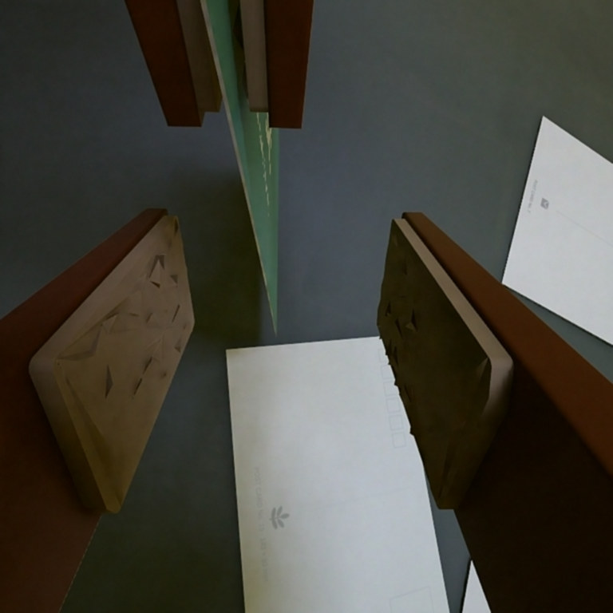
Input: If you measured straight from the point at (257, 603) to the point at (484, 242) with a ruler, what would you get?
Output: 22.2cm.
Input: Depth ordering question: the point at (49, 245) in front of the point at (580, 0) relative to the camera?
Output: Yep.
Input: In the actual world, the point at (408, 543) is how far from the point at (305, 500)?
Output: 5.5cm.
Input: Along the viewing direction, how far away is the point at (408, 543)?
Output: 17.7cm.
Input: camera to the point at (257, 603) distance pls
Output: 15.4cm.
Input: From this vantage point, how far off is the point at (202, 347)?
Output: 17.1cm.
